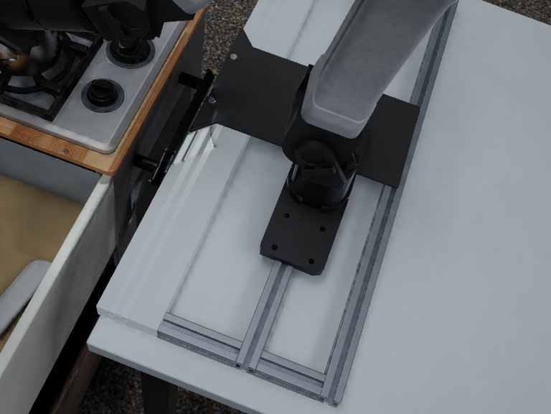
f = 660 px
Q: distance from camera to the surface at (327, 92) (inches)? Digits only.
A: 21.7
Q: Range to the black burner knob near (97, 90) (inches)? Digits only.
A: 30.0
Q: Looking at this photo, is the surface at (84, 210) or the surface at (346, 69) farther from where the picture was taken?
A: surface at (84, 210)
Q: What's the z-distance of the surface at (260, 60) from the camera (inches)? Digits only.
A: 31.6
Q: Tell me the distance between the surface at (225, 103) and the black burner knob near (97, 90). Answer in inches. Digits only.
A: 5.9
